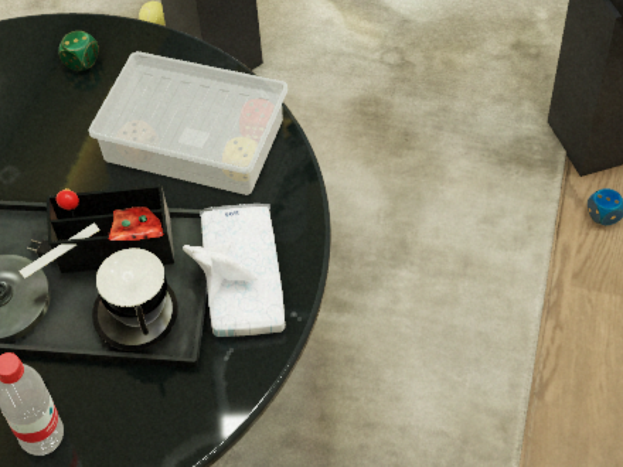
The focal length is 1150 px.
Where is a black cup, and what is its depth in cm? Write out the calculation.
Location: (133, 300)
Edge pixels: (100, 266), (164, 304)
Apparent size = √((164 - 100)² + (304 - 266)²) = 74 px
Actual size ≈ 9.9 cm
Depth = focal length × actual size / apparent size = 1150 × 9.9 / 74 = 153.9 cm
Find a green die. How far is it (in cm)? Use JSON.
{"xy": [72, 50], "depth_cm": 189.4}
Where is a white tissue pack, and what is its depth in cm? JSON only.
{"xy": [249, 283], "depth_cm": 157.6}
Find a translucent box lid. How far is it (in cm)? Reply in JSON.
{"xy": [230, 115], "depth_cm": 174.2}
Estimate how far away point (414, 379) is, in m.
1.93
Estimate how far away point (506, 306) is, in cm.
199.7
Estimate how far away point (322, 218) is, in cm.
166.8
